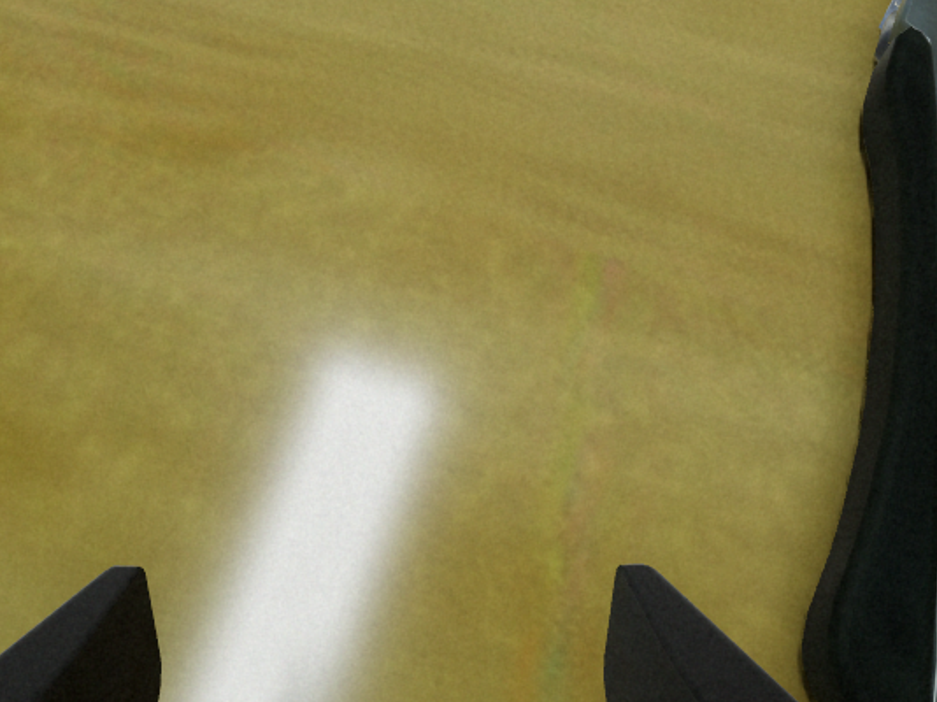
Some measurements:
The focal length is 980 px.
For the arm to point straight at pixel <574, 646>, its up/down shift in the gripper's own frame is 3.7cm down.
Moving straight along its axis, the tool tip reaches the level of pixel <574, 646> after 3.1cm.
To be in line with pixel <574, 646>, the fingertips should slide 2.5cm right.
